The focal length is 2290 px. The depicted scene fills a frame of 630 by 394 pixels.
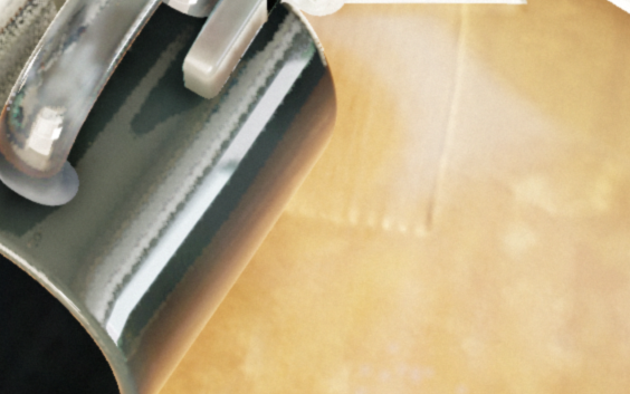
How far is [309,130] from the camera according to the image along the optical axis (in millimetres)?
514

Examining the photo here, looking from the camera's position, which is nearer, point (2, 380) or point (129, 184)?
point (129, 184)

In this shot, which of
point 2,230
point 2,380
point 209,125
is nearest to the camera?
point 2,230

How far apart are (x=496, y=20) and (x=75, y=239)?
186 mm

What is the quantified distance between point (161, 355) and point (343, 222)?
101mm

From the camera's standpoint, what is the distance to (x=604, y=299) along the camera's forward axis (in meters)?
0.572

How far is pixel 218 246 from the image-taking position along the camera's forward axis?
49.1cm

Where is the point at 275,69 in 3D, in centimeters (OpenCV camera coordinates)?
(-0.9, -2.8, 50.1)

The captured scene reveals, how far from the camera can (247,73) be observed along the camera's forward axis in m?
0.496

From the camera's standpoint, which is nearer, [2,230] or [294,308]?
[2,230]

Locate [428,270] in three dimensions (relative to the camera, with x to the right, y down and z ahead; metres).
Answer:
(0.028, 0.018, 0.567)

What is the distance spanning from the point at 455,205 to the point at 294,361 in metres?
0.063

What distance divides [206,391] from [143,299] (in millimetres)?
73

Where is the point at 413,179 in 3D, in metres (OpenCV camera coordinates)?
(0.025, -0.005, 0.581)

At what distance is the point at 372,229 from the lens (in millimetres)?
571

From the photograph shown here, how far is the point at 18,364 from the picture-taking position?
52.8 cm

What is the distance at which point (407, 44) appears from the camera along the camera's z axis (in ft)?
1.975

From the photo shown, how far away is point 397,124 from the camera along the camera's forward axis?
58.8cm

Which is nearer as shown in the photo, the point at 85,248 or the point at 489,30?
the point at 85,248

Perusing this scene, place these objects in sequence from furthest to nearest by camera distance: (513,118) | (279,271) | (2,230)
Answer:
(513,118), (279,271), (2,230)

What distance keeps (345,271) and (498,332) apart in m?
0.040

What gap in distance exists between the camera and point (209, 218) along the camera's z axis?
0.486 meters

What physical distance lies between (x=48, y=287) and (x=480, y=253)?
0.489 feet
